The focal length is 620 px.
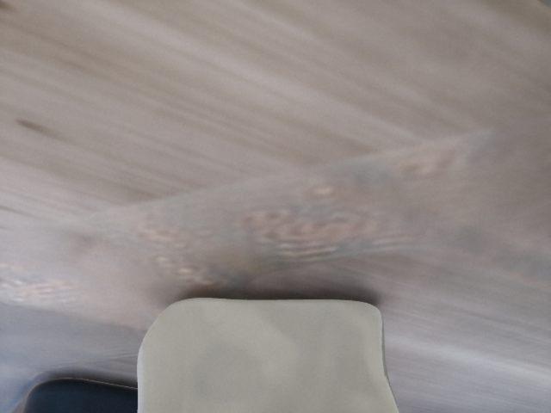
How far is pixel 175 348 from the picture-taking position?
0.143m

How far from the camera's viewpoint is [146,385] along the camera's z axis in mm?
143

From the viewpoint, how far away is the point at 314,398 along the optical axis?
138 millimetres

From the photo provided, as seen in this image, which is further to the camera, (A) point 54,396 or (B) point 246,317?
(A) point 54,396

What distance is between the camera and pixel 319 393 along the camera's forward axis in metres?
0.139

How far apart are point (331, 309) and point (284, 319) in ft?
0.039

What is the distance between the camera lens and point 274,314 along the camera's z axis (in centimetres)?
15.0

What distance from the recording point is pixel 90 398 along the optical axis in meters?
0.211

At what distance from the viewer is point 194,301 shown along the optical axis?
0.150m

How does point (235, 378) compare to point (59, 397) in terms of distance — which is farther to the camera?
point (59, 397)

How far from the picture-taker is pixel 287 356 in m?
0.144

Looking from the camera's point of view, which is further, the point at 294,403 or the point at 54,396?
the point at 54,396

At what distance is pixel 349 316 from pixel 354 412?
0.078ft

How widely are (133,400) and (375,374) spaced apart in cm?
10.8

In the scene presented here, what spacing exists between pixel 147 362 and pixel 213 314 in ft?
0.063

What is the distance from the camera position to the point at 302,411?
5.36 inches

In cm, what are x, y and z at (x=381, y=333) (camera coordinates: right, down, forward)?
(2.7, 3.2, 15.7)

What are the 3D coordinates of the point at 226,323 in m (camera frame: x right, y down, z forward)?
(-0.012, 0.028, 0.146)

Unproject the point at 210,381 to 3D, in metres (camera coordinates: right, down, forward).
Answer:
(-0.015, 0.039, 0.138)
